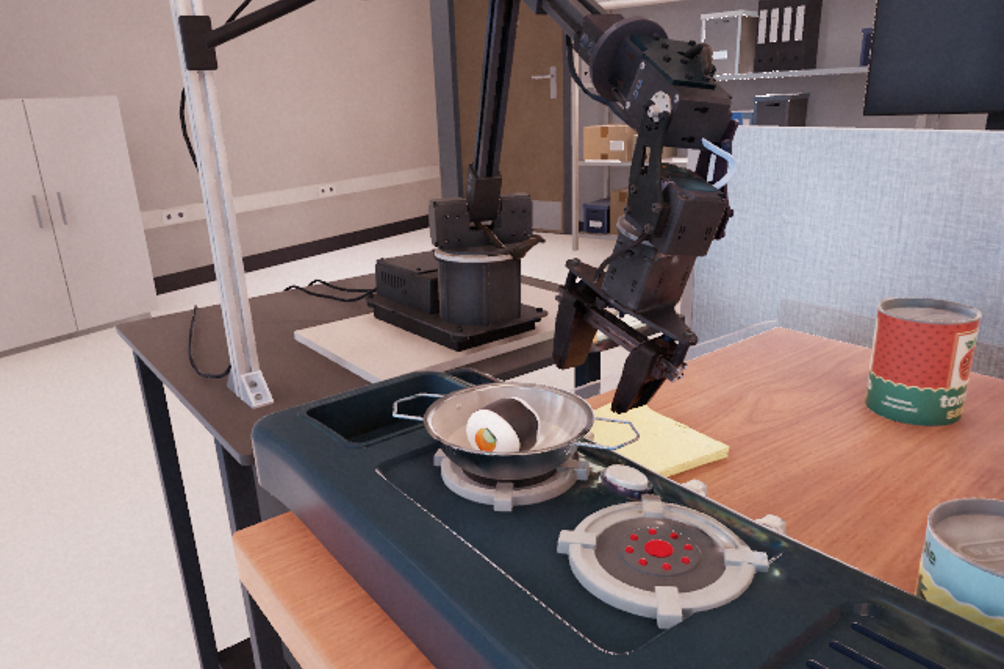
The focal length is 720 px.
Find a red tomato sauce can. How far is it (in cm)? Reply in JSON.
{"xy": [925, 358], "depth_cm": 51.9}
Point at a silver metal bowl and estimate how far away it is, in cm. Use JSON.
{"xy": [562, 413], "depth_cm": 43.8}
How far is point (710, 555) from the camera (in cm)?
32.9
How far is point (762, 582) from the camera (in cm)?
31.0
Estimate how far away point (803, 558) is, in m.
0.324
